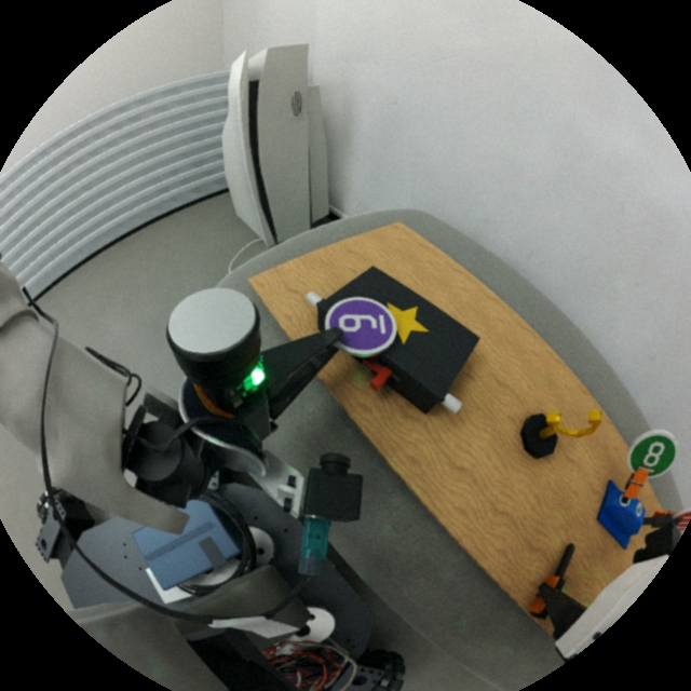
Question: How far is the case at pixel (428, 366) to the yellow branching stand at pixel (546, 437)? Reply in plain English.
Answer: Taking depth into account, the case at pixel (428, 366) and the yellow branching stand at pixel (546, 437) are 15.8 cm apart.

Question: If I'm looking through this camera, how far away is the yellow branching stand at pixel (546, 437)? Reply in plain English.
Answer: In camera coordinates, the yellow branching stand at pixel (546, 437) has a depth of 20.7 cm.

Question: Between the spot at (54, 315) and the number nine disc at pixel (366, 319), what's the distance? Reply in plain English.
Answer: The actual distance between the spot at (54, 315) and the number nine disc at pixel (366, 319) is close to 141.6 cm.

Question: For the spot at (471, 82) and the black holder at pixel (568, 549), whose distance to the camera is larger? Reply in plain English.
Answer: In this photo, of the spot at (471, 82) and the black holder at pixel (568, 549), the more distant one is the spot at (471, 82).

